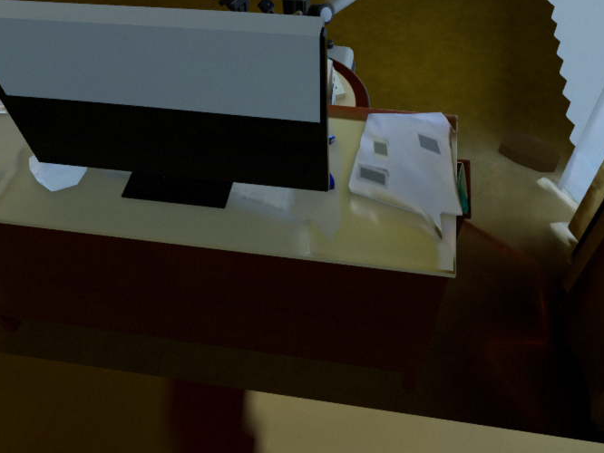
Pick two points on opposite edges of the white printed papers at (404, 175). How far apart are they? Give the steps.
True size: about 26.1 cm
Opposite edges: (351, 177), (455, 175)
Size in pixels = sqrt((455 - 351)^2 + (177 - 175)^2) = 104 px
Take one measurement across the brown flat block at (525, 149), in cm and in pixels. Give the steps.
True size: about 24.8 cm
Opposite edges: (501, 140), (558, 162)
Size in pixels = sqrt((558 - 501)^2 + (162 - 140)^2) = 61 px
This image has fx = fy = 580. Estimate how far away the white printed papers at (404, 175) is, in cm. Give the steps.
Distance = focal length * true size / size in pixels = 580 * 26.1 / 104 = 145.6 cm
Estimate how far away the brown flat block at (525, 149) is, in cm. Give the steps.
Distance = focal length * true size / size in pixels = 580 * 24.8 / 61 = 235.8 cm
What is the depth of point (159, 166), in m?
1.40
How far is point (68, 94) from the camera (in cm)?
123.3
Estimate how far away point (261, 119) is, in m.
1.21
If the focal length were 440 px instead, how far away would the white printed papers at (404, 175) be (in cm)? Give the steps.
Distance = focal length * true size / size in pixels = 440 * 26.1 / 104 = 110.4 cm
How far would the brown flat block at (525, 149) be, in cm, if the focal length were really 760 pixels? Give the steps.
Distance = focal length * true size / size in pixels = 760 * 24.8 / 61 = 309.0 cm
